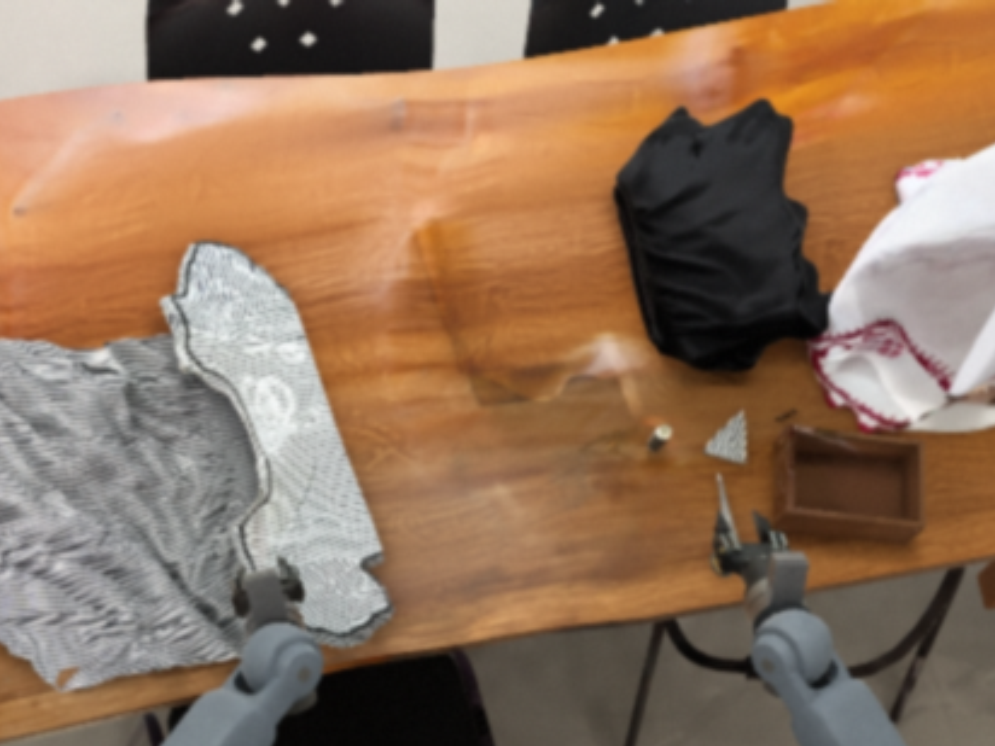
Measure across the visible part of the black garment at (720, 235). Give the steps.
Real span ≈ 38.9 cm
Edges: (691, 116), (753, 366)
Span in the image = sqrt((753 - 691)^2 + (366 - 116)^2) = 258 px
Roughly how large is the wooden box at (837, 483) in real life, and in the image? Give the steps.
Real span ≈ 21.4 cm
Edges: (772, 476), (924, 494)
Span in the image = sqrt((924 - 772)^2 + (494 - 476)^2) = 153 px
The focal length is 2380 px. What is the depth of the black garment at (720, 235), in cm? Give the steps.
Distance from the camera = focal length * real span / span in the image = 2380 * 38.9 / 258 = 358.8 cm
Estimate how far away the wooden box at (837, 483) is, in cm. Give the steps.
Distance from the camera = focal length * real span / span in the image = 2380 * 21.4 / 153 = 332.9 cm
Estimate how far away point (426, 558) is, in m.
3.317
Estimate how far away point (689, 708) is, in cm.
409.8
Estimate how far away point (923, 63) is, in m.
3.737
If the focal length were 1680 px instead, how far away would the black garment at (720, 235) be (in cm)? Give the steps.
Distance from the camera = focal length * real span / span in the image = 1680 * 38.9 / 258 = 253.3 cm
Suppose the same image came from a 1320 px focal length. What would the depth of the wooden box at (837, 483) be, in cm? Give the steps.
Distance from the camera = focal length * real span / span in the image = 1320 * 21.4 / 153 = 184.6 cm
